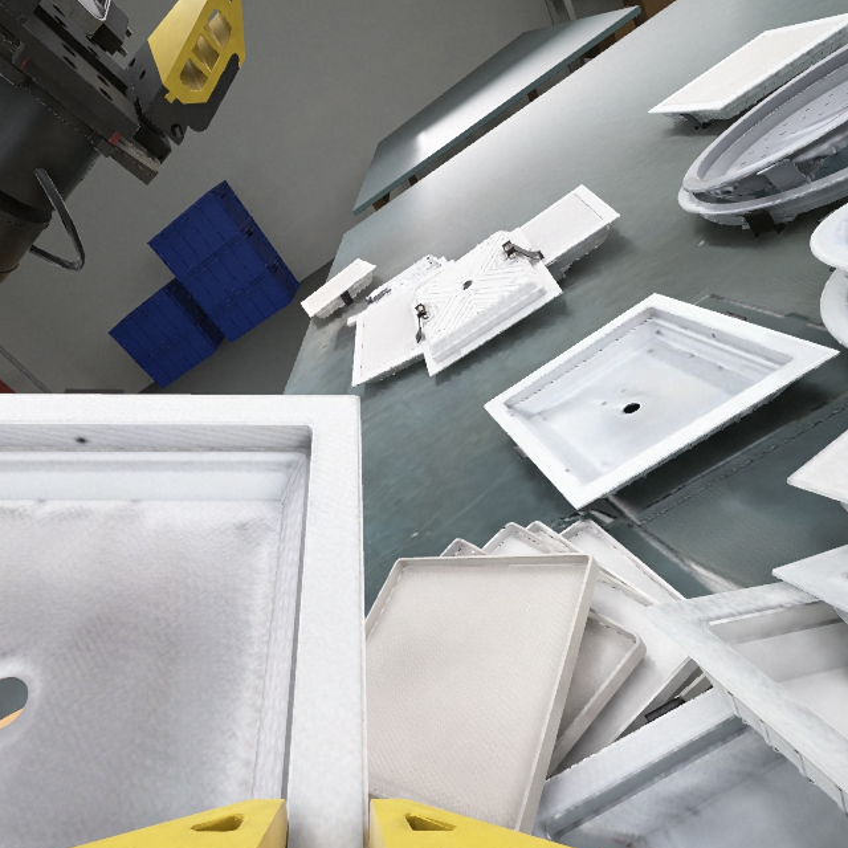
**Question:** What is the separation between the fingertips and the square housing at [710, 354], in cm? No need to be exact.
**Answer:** 37

